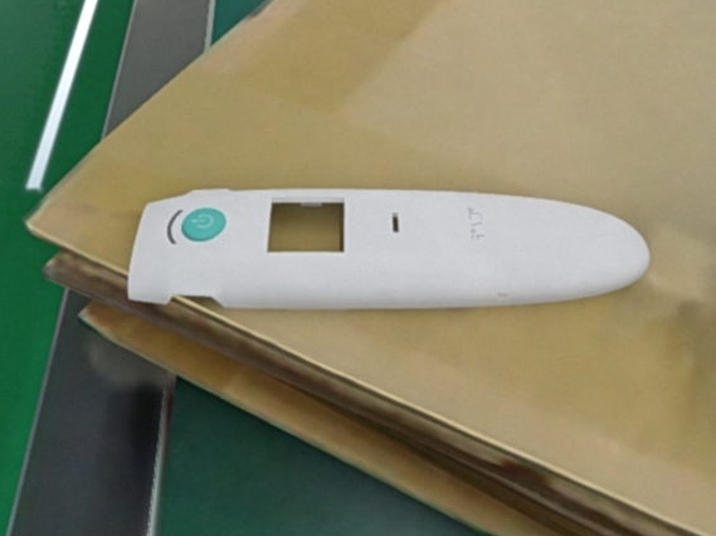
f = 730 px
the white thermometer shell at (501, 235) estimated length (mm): 134
